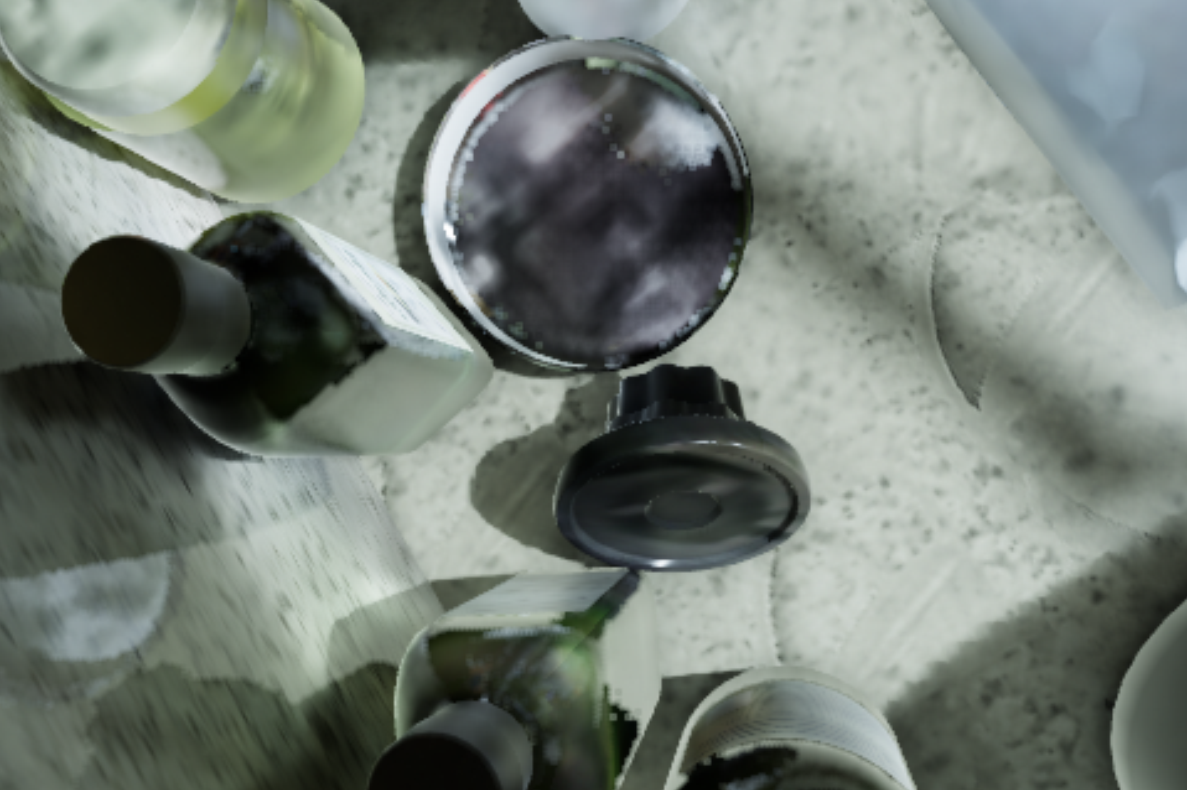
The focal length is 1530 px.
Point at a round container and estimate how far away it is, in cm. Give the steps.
Location: (581, 224)
Opposite edges: (587, 39), (587, 373)
Span in the image = 373 - 39 = 334 px
True span ≈ 12.7 cm
Distance from the camera = focal length · true span / span in the image = 1530 · 12.7 / 334 = 58.2 cm
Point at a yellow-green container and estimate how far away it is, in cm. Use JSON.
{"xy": [147, 50], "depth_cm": 43.0}
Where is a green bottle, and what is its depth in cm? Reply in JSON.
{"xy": [541, 716], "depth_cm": 37.3}
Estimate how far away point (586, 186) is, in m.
0.588
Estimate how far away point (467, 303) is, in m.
0.580
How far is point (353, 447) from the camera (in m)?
0.500
